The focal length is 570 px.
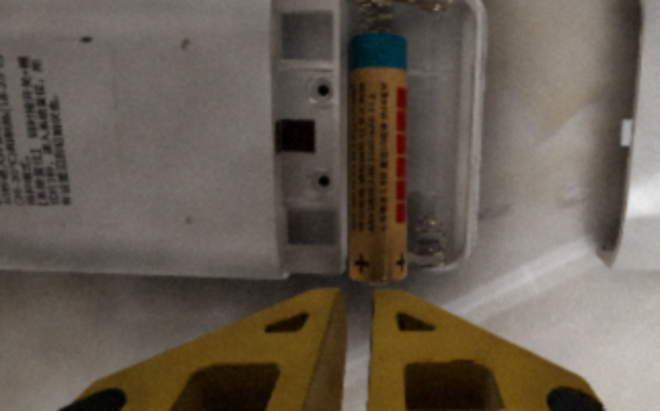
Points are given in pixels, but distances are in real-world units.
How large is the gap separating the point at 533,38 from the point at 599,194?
0.034 m

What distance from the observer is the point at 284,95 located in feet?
0.325

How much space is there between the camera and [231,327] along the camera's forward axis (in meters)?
0.078

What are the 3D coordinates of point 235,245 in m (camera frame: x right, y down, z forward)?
(-0.016, 0.007, 0.103)

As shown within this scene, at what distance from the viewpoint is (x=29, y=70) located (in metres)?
0.101

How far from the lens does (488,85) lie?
108mm

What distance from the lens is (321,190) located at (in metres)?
0.102

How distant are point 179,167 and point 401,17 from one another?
47mm

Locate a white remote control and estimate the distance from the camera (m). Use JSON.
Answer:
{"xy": [56, 128], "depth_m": 0.102}

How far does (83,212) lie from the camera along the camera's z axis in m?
0.106

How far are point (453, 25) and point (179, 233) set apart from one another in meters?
0.060

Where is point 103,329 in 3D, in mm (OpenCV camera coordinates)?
(-49, 27, 134)

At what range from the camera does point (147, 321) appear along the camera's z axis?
132mm

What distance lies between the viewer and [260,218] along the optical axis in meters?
0.100

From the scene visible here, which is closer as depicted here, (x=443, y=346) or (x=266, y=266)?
(x=443, y=346)
